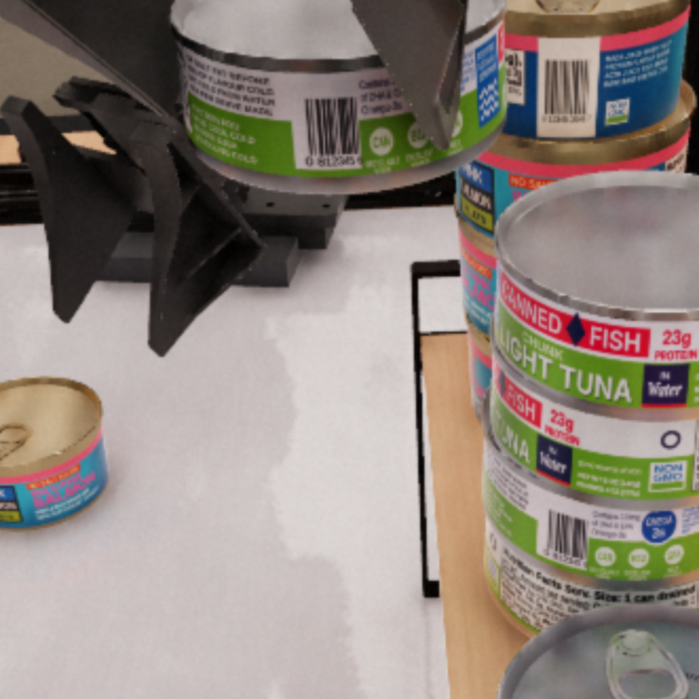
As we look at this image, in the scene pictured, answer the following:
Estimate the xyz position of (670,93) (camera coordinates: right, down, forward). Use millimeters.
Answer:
(106, -84, 436)

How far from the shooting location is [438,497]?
47.3 cm

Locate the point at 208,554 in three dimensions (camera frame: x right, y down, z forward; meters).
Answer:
(-0.072, 0.105, 0.684)

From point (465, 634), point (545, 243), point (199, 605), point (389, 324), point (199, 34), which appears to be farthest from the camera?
point (389, 324)

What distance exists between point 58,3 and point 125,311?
2.016 ft

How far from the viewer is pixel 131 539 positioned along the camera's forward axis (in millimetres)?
698

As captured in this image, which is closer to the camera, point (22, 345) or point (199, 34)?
point (199, 34)

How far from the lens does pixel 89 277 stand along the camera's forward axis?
756mm

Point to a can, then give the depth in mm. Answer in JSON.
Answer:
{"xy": [49, 497], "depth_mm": 700}

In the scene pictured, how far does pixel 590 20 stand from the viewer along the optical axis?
404 millimetres

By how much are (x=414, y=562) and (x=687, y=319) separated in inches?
14.35

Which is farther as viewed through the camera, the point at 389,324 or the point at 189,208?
the point at 389,324

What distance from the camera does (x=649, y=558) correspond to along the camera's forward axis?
37.1cm

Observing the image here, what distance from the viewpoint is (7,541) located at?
0.703m

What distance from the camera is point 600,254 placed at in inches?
14.18

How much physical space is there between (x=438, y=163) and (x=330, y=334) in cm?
54.2

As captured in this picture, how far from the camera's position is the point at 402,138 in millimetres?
316

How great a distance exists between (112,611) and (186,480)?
106mm
